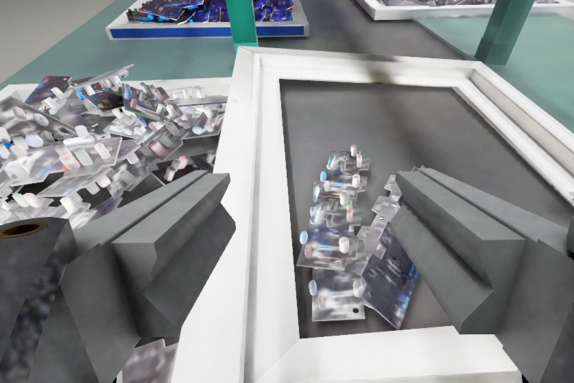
Q1. left or right of the jaws: the loose circuit board seen at 103,155
A1. left

Q2. What's the approach distance from the fingertips to the loose circuit board seen at 103,155?
A2. ~10.8 centimetres

Q3. What's the distance from my viewpoint to the spot at 398,153?
A3. ~33.6 centimetres

Q4. State whether the spot at 343,140 appears left or right of the gripper.
A4. right

Q5. Is the gripper to the left of the spot at 527,144 in the image?
A5. yep

Q6. What forward advance puts the fingertips level with the spot at 343,140?
A6. ~25.9 centimetres

